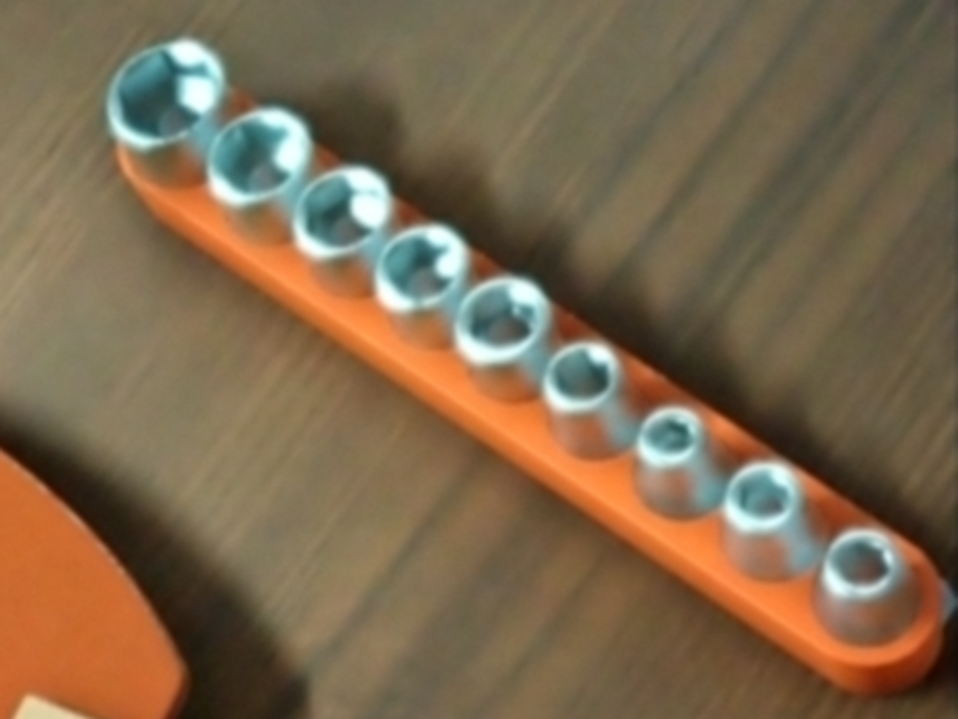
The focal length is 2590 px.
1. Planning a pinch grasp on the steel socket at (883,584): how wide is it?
around 11 mm
